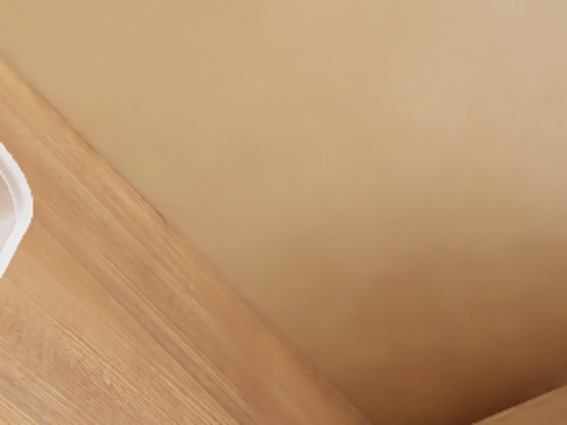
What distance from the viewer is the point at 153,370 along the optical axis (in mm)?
614

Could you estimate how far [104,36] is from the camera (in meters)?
0.629

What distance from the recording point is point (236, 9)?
0.625 m

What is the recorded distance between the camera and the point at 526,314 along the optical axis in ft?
2.798

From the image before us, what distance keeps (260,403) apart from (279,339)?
0.327 feet

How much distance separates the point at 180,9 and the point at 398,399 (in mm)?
445

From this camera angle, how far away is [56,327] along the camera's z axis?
543 millimetres

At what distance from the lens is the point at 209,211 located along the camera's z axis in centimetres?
73.6

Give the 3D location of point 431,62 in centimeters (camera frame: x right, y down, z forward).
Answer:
(9.8, -9.9, 66.8)

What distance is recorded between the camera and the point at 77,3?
0.612 metres

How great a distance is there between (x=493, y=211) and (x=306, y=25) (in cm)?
22.6

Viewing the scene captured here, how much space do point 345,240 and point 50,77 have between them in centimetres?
25.2

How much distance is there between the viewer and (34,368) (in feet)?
1.665

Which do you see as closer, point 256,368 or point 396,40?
point 396,40

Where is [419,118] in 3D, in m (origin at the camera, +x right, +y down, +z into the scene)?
(0.094, -0.065, 0.698)

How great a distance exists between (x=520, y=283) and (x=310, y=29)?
30.9cm

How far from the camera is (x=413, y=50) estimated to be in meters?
0.659

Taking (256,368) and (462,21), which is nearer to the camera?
(462,21)

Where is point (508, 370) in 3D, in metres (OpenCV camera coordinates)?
(0.202, 0.142, 0.902)

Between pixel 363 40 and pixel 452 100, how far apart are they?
0.271ft
